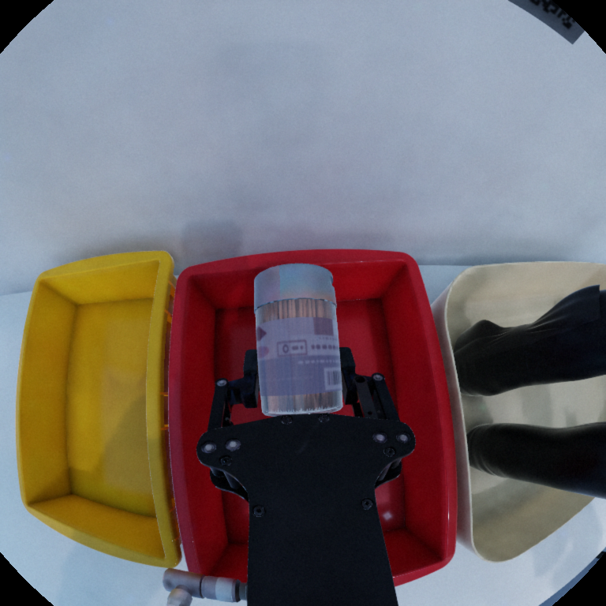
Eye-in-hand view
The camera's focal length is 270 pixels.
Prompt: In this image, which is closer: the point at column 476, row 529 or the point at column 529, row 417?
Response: the point at column 476, row 529

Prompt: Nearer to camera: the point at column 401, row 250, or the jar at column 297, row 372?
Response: the jar at column 297, row 372

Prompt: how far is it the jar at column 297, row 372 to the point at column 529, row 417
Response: 275 mm

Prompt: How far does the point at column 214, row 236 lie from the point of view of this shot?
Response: 216 mm

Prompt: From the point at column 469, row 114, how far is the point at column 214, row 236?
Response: 209 mm

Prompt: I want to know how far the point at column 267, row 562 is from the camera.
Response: 54 mm

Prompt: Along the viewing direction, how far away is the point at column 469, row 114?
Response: 108 mm

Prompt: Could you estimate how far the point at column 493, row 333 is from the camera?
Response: 180 mm

